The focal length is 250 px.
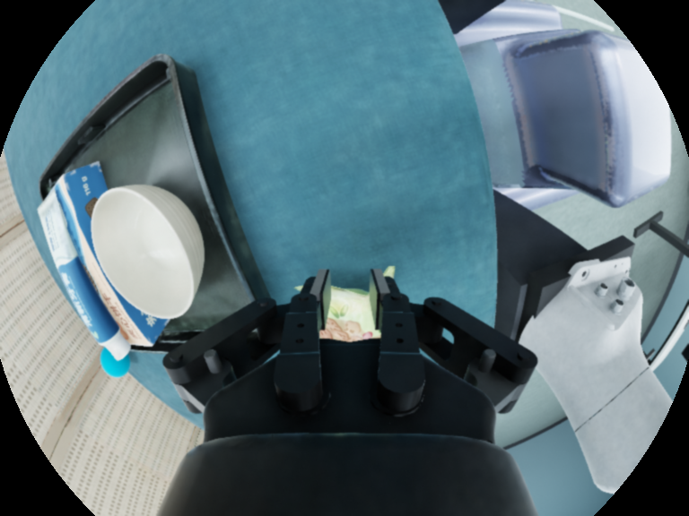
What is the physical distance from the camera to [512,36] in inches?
7.33

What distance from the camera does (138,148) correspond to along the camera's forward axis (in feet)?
0.504

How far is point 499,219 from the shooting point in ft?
1.185

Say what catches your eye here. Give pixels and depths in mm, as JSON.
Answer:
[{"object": "cream bowl", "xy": [138, 248], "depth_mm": 185}]

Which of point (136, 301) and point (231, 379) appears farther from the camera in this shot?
point (136, 301)

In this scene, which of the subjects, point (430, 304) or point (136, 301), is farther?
point (136, 301)

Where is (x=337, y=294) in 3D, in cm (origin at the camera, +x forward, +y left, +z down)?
(19.6, 0.5, 2.9)

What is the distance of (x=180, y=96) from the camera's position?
111 millimetres

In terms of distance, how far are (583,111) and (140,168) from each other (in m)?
0.455

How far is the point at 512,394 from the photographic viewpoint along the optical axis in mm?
62

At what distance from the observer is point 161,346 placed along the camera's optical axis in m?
0.252

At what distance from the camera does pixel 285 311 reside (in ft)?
0.365

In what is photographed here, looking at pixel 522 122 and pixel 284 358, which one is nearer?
pixel 284 358

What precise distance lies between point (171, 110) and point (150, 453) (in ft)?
3.233

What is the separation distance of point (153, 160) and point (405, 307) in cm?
23.0

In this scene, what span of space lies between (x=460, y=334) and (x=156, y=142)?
253 millimetres

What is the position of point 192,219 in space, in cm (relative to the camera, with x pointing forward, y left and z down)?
(16.1, 11.5, -3.0)

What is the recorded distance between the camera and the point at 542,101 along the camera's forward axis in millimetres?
201
